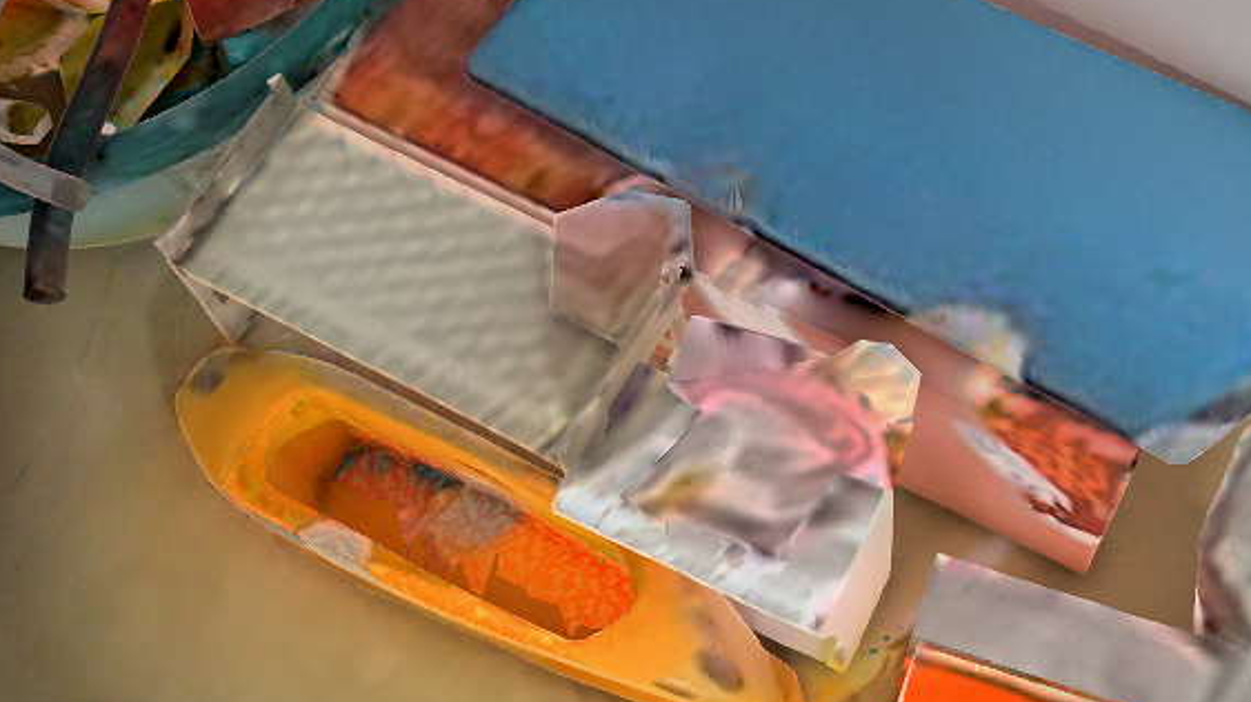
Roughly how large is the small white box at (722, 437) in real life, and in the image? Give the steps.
True span ≈ 10.5 cm
Endpoints: (622, 387), (892, 522)
Span in pixels = √((892 − 622)² + (522 − 387)²) = 302 px
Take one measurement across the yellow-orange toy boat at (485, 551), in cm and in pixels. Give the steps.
True span ≈ 6.6 cm
Endpoints: (450, 623), (530, 463)
Span in pixels = √((530 − 450)² + (623 − 463)²) = 179 px
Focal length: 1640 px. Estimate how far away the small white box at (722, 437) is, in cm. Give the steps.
Depth = focal length × true span / span in pixels = 1640 × 10.5 / 302 = 57.0 cm
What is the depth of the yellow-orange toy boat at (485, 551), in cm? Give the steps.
Depth = focal length × true span / span in pixels = 1640 × 6.6 / 179 = 60.5 cm
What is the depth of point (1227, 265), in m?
0.575
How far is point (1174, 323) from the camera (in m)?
0.567
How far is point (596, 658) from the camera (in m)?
0.584
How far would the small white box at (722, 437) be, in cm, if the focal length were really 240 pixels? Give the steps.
Depth = focal length × true span / span in pixels = 240 × 10.5 / 302 = 8.3 cm
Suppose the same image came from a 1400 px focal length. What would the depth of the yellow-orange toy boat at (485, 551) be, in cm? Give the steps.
Depth = focal length × true span / span in pixels = 1400 × 6.6 / 179 = 51.6 cm
